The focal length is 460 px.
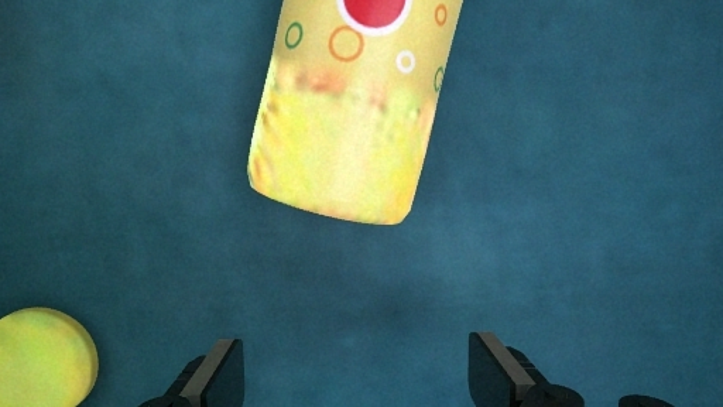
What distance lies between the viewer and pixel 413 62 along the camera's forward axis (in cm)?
13.5

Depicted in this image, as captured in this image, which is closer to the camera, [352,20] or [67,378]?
[352,20]

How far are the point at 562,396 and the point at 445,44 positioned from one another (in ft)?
0.34

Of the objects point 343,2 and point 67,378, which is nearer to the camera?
point 343,2

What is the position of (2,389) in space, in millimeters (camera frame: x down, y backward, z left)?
(79, -195, 154)

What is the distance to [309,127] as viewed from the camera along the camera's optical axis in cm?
13.4

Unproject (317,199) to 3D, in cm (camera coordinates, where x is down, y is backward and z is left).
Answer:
(-0.1, -13.5, 1.3)

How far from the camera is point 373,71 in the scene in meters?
0.13

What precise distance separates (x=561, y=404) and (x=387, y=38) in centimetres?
10.3

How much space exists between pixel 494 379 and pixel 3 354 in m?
0.20

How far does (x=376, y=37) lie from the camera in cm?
13.0

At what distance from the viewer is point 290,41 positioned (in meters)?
0.14

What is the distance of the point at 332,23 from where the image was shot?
13.0 centimetres

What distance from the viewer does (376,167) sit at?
0.14 meters

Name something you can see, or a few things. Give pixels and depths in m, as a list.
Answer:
- yellow squeeze bottle (377, 105): 0.133 m

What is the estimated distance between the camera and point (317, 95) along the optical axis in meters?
0.13

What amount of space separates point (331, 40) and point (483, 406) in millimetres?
115
